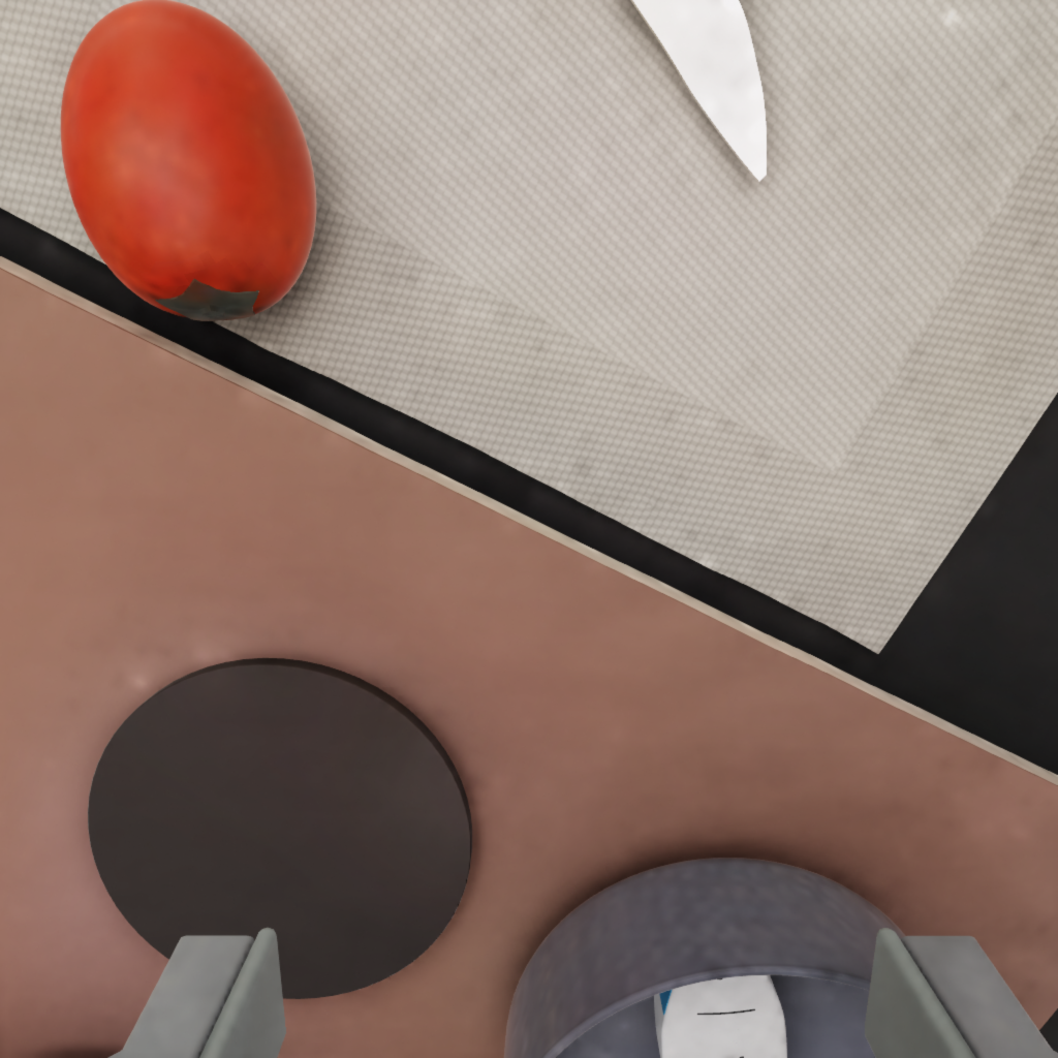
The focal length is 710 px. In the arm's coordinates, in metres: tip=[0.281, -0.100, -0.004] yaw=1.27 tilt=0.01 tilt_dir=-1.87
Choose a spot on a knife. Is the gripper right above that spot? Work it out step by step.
Knife: pixel (718, 36)
Where the gripper would land: (557, 690)
Offset right in the image ≈ 0.039 m
Offset up in the image ≈ 0.157 m
Image right, in the arm's axes = (cos(yaw), sin(yaw)) = (cos(1.27), sin(1.27)) = (0.296, 0.955)
Image up, in the arm's axes = (-sin(yaw), cos(yaw)) = (-0.955, 0.296)
Move = offset right × image right + offset up × image up = 0.039 × (0.296, 0.955) + 0.157 × (-0.955, 0.296) = (-0.138, 0.084) m
Goal = tip + move = (0.281, -0.100) + (-0.138, 0.084) = (0.143, -0.016) m
Length of the move = √((-0.138)² + 0.084²) = 0.162 m
Lined up (within 0.02 m)? 0.162 ≥ 0.02, so no
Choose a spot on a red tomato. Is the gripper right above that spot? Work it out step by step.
Red tomato: pixel (214, 244)
Where the gripper would land: (557, 690)
Offset right in the image ≈ -0.071 m
Offset up in the image ≈ 0.104 m
Image right, in the arm's axes = (cos(yaw), sin(yaw)) = (cos(1.27), sin(1.27)) = (0.296, 0.955)
Image up, in the arm's axes = (-sin(yaw), cos(yaw)) = (-0.955, 0.296)
Move = offset right × image right + offset up × image up = -0.071 × (0.296, 0.955) + 0.104 × (-0.955, 0.296) = (-0.120, -0.037) m
Goal = tip + move = (0.281, -0.100) + (-0.120, -0.037) = (0.161, -0.137) m
Length of the move = √((-0.120)² + (-0.037)²) = 0.126 m
Lined up (within 0.02 m)? 0.126 ≥ 0.02, so no
